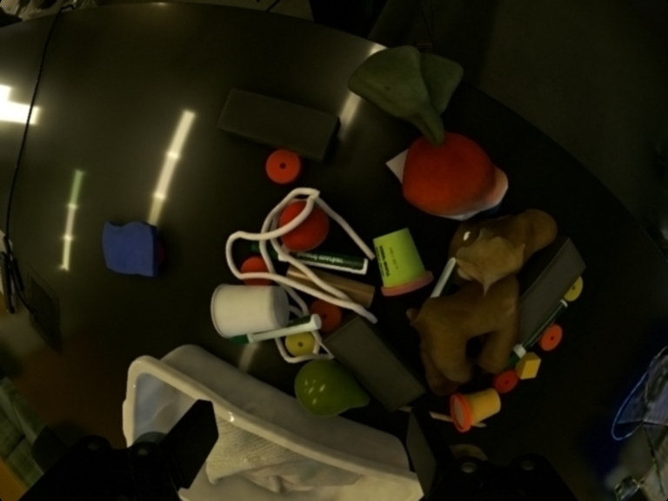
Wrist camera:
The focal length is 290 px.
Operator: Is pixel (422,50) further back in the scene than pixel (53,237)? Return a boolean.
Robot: true
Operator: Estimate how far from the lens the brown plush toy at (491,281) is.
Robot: It's roughly 23.0cm from the lens.
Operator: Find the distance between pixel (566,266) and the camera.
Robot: Approximately 25.2cm.
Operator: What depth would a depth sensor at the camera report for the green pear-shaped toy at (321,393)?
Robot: Approximately 26.1cm.
